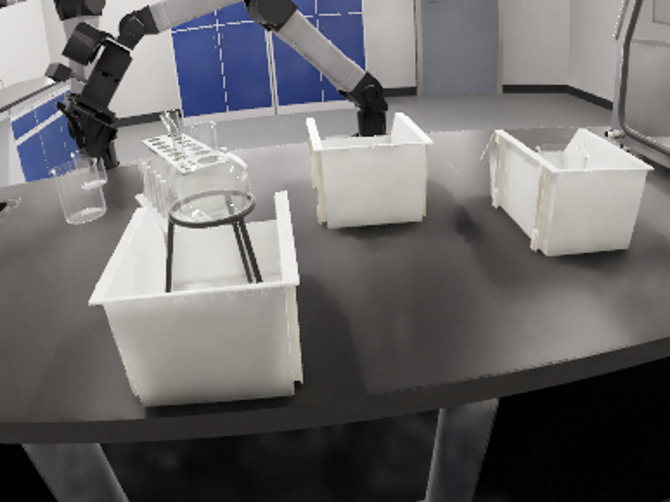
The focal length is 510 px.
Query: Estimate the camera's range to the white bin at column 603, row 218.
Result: 22.2 in
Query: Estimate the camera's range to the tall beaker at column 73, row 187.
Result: 27.9 in
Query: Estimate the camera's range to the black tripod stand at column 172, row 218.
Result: 16.5 in
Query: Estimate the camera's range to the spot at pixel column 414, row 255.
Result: 23.7 in
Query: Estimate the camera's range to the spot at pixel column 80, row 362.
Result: 17.3 in
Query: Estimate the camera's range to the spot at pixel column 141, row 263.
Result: 17.3 in
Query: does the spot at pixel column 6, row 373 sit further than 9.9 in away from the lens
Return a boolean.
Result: True
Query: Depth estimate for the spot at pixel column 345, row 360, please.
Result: 17.3 in
